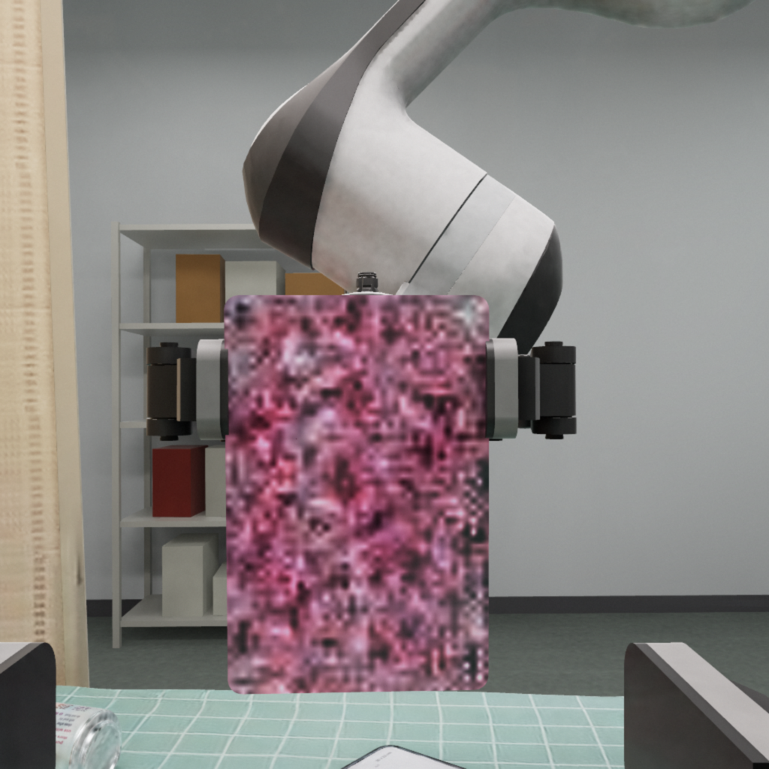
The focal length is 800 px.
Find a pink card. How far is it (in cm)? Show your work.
Location: (321, 566)
Edge pixels: (356, 295), (356, 692)
Size in the image = 692 − 295 = 397 px
Actual size ≈ 8.7 cm
Distance = focal length × actual size ÷ size in the image = 800 × 8.7 ÷ 397 = 17.5 cm
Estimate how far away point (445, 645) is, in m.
0.175
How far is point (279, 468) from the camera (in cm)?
17.2
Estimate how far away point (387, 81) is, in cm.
41.0
